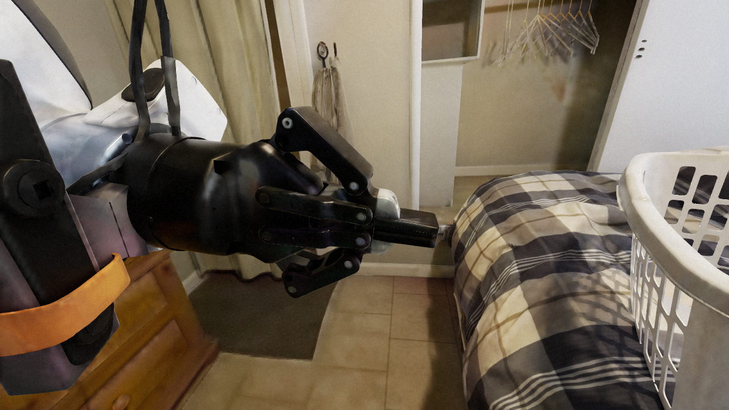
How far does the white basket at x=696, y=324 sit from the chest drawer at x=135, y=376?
52 in
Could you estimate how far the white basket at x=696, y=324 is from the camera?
10 in
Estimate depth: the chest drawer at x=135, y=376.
34 in
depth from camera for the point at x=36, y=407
25 in
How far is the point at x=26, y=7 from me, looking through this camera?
6 in
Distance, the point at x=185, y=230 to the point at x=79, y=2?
69 in
